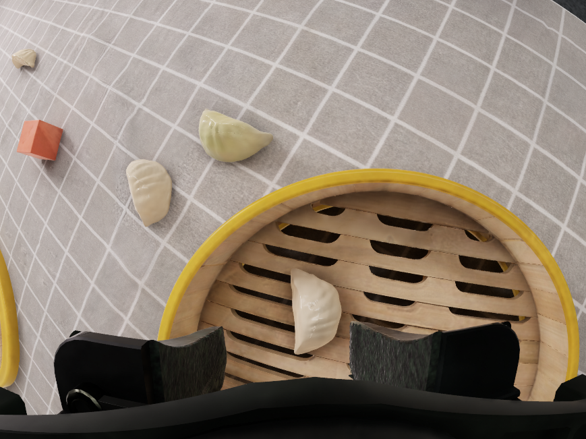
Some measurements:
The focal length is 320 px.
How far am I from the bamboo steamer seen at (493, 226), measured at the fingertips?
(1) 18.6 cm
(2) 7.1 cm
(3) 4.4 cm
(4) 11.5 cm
(4) 11.5 cm
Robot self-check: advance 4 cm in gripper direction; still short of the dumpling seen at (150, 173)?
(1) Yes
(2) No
(1) Yes
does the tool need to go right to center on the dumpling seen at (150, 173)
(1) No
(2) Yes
(1) No
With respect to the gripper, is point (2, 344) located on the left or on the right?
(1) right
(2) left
(2) left
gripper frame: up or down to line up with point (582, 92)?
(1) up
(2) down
(1) up
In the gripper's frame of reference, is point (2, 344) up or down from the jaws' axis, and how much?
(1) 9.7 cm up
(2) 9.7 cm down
(2) 9.7 cm down
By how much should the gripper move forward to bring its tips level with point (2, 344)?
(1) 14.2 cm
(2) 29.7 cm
(1) 14.2 cm
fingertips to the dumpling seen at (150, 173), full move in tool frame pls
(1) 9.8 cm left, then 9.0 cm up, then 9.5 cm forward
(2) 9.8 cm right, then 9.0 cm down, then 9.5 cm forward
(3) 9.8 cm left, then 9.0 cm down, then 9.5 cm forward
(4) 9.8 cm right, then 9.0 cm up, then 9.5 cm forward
(1) 9.8 cm left, then 9.0 cm up, then 9.5 cm forward
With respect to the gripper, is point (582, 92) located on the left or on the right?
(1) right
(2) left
(1) right
